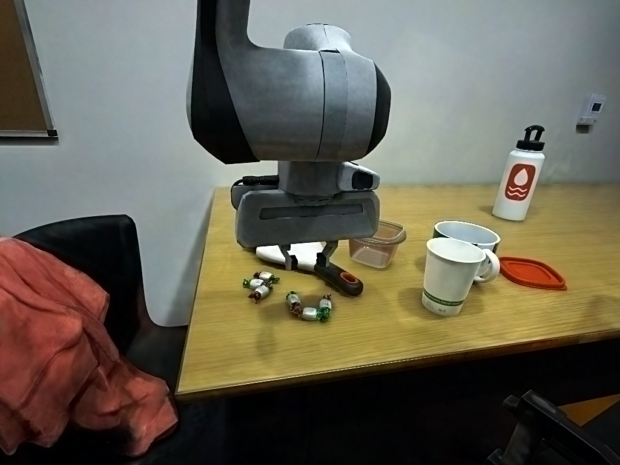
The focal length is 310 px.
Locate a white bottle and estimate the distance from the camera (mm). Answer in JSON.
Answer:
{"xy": [520, 191], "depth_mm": 935}

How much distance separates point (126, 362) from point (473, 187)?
4.539 feet

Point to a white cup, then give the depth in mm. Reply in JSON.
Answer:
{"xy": [446, 280], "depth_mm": 482}

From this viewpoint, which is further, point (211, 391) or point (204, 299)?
point (204, 299)

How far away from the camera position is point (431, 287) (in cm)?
50.8

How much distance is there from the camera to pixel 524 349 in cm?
46.8

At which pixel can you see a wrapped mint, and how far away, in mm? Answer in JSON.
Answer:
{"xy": [315, 315], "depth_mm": 480}

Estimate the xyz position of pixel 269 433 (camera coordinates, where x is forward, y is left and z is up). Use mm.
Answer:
(576, 74, -372)

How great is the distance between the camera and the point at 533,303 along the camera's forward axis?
56.2 centimetres

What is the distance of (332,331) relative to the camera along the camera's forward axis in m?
0.466

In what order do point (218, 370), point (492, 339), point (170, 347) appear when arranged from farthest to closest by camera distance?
point (170, 347), point (492, 339), point (218, 370)

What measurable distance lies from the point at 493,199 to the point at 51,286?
1.337m

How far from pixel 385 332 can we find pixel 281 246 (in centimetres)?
20.7

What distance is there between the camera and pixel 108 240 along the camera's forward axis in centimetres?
66.9

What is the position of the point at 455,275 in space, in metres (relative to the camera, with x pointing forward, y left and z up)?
(0.474, -0.221, -0.066)

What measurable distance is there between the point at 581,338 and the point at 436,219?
508 mm

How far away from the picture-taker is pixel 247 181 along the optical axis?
1.259 ft

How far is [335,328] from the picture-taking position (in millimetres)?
472

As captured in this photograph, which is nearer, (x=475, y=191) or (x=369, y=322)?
(x=369, y=322)

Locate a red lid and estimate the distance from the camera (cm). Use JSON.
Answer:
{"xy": [536, 276], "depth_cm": 64.1}

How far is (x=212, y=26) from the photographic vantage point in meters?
0.219
